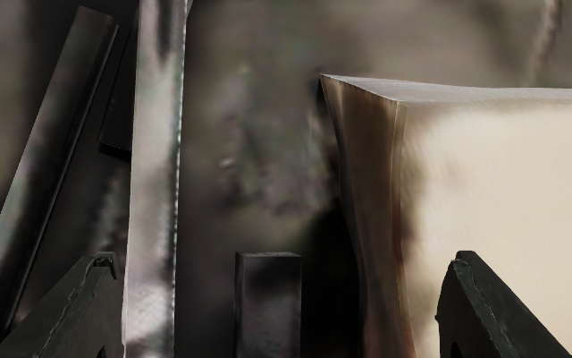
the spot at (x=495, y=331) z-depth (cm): 8.4
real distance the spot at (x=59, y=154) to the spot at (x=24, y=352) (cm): 20.7
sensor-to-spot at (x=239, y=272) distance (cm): 29.6
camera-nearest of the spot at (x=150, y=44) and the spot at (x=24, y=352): spot at (x=24, y=352)
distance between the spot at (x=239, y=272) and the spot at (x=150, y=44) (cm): 10.4
